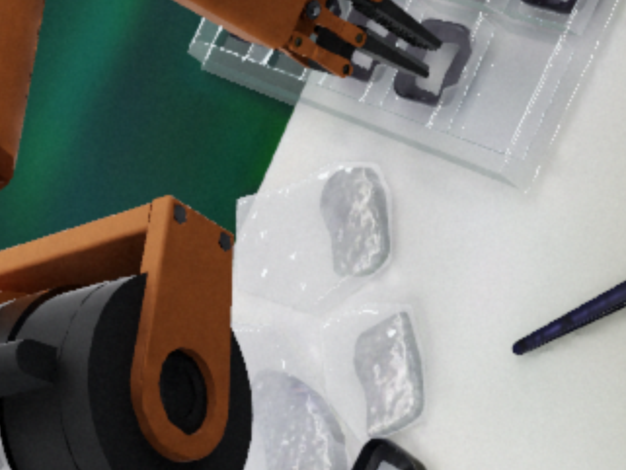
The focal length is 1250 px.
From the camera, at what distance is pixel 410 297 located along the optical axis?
0.754m

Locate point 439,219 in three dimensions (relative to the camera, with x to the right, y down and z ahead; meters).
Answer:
(0.075, -0.010, 0.755)

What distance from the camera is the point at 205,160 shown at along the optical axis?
2.970 feet

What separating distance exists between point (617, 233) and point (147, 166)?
396mm

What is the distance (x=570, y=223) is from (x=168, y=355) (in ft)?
1.442

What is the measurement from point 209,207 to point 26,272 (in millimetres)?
558

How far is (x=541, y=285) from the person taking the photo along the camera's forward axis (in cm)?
70.0

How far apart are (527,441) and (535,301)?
7.6 cm

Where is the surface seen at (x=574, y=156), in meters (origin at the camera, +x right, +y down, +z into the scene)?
(0.145, -0.044, 0.708)

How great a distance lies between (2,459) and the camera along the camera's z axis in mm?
285

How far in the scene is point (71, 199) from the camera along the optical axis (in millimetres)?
996

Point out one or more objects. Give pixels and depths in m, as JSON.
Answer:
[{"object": "clear tray", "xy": [494, 139], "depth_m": 0.741}, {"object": "dark tweezers", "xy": [603, 303], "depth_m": 0.664}]

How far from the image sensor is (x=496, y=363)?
2.312 ft

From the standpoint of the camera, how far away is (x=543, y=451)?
2.208 feet

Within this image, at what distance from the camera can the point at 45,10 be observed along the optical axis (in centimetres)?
109.5
